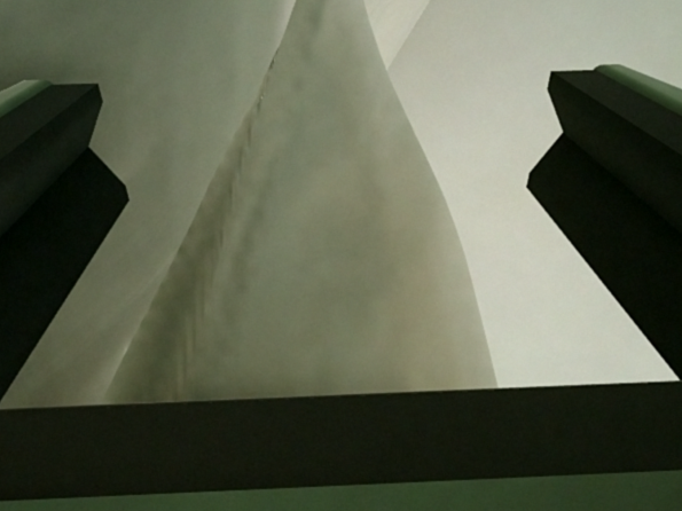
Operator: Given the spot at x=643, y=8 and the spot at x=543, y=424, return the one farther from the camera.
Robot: the spot at x=643, y=8
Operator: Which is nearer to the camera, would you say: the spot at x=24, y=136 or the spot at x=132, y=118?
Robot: the spot at x=24, y=136
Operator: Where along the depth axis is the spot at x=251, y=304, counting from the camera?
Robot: ~74 mm
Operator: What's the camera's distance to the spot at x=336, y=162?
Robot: ~86 mm
